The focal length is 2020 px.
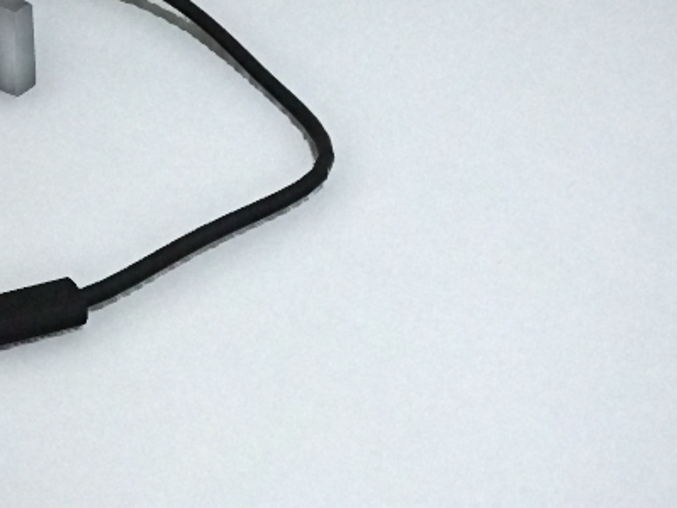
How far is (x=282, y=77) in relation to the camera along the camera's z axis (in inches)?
17.59

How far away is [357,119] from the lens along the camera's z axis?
0.434m

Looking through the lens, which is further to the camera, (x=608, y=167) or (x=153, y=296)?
(x=608, y=167)

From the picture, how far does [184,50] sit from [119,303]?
0.095 metres

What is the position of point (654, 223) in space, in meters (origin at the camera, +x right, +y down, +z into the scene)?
(0.064, -0.006, 0.410)

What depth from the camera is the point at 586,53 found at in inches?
18.31

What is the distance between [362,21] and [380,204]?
7.6cm

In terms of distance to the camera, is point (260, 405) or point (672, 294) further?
point (672, 294)

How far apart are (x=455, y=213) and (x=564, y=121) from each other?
1.80 inches

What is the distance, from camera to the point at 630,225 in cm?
40.9

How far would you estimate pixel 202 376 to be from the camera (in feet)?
1.180

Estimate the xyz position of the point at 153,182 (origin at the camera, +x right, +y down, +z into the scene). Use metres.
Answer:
(-0.037, -0.014, 0.409)

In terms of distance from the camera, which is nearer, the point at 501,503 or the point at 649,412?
the point at 501,503

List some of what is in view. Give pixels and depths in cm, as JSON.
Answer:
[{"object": "black charging cable", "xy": [58, 296], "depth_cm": 36.4}]

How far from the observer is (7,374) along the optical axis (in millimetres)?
356

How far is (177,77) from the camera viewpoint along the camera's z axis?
443mm

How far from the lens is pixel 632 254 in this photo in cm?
40.0
